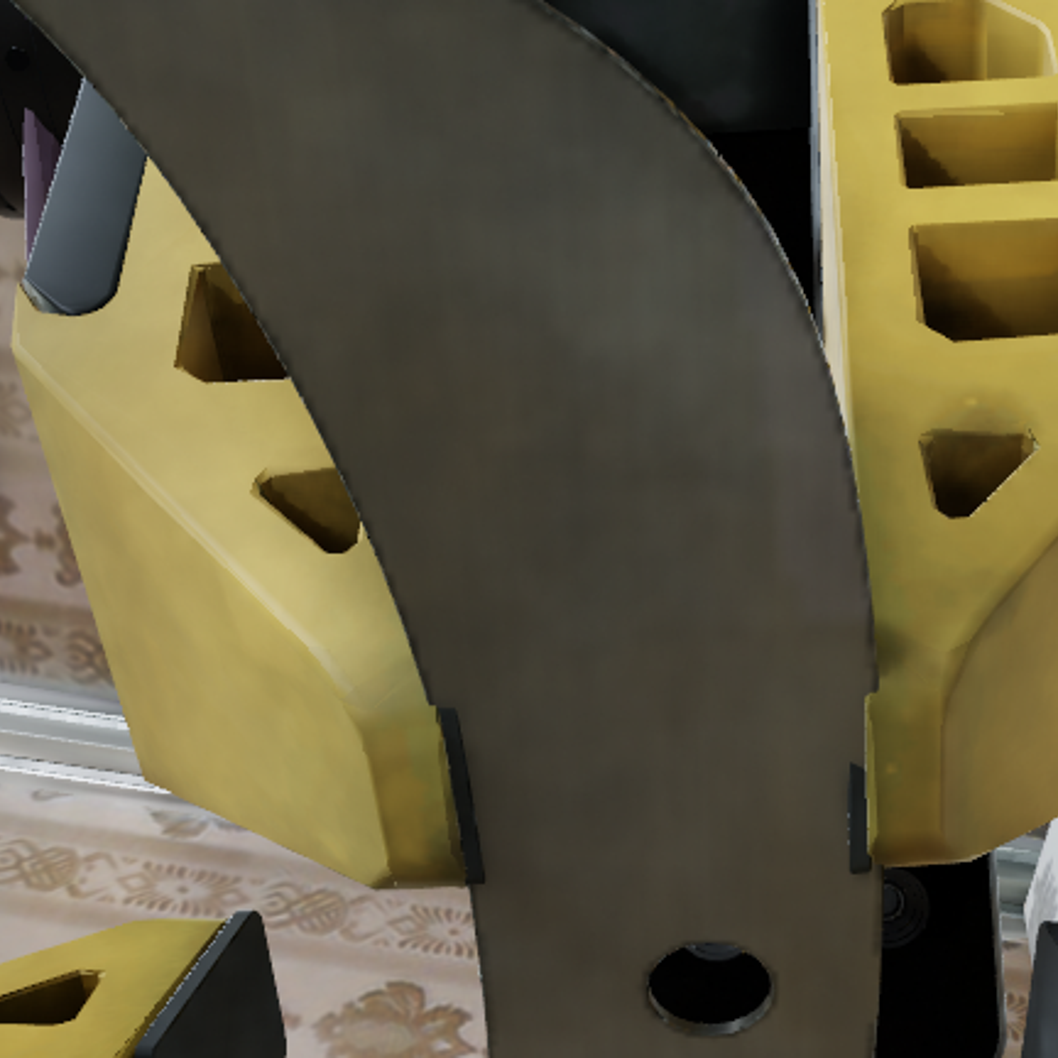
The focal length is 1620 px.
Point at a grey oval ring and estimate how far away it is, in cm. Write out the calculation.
Pixel: (586, 405)
Edge pixels: (377, 558), (826, 355)
Size in the image = √((826 − 377)² + (558 − 355)²) = 493 px
Actual size ≈ 2.2 cm
Depth = focal length × actual size / size in the image = 1620 × 2.2 / 493 = 7.2 cm
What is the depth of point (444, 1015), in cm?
75.7
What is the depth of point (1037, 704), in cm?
8.3
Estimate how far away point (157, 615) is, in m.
0.091
